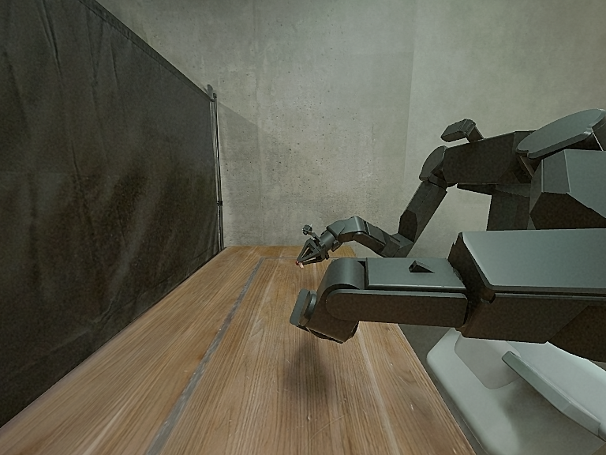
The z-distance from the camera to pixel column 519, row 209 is twenty-five inches.
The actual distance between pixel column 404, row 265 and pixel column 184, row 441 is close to sixteen inches.
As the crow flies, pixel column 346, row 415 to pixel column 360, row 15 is sixty-two inches.
